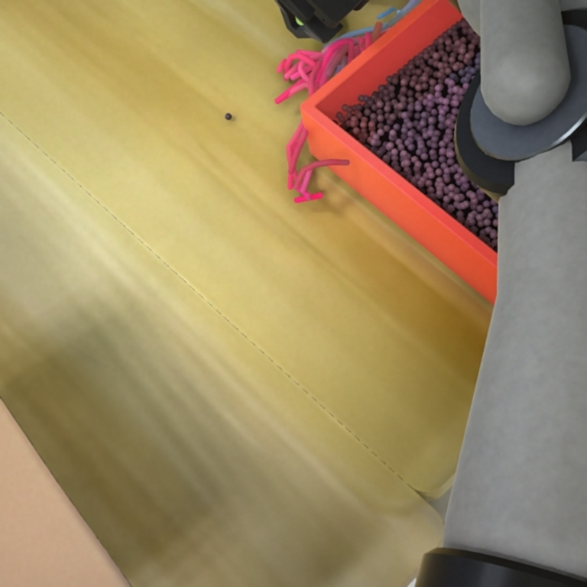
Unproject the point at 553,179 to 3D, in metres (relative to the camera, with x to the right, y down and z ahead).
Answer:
(0.100, -0.044, 0.434)

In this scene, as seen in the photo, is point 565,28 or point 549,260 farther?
point 565,28

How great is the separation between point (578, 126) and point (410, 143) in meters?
0.423

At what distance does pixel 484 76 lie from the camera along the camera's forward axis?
451mm

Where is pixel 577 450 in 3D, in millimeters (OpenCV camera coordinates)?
(96, 53, 380)

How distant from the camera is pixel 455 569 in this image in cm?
37.7

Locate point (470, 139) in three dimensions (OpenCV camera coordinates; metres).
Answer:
(0.075, -0.065, 0.478)

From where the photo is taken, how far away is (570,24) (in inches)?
18.37

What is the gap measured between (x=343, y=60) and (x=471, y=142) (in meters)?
0.435

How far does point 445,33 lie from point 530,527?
0.607 meters

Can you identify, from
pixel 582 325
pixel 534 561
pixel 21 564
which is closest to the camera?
pixel 534 561

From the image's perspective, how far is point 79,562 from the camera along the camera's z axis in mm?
566

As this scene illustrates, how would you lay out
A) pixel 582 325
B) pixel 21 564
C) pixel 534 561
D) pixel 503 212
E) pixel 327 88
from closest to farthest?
pixel 534 561, pixel 582 325, pixel 503 212, pixel 21 564, pixel 327 88

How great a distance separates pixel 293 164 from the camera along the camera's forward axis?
2.803 feet

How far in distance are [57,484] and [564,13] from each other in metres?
0.337

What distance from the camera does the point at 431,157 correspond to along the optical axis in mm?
855

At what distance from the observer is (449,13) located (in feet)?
2.948

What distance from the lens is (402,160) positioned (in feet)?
2.804

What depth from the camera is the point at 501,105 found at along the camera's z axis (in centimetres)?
44.7

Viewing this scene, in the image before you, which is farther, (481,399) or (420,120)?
(420,120)

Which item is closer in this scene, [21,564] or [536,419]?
[536,419]

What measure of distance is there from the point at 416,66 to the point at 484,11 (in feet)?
1.431

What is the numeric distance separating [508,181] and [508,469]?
0.125m
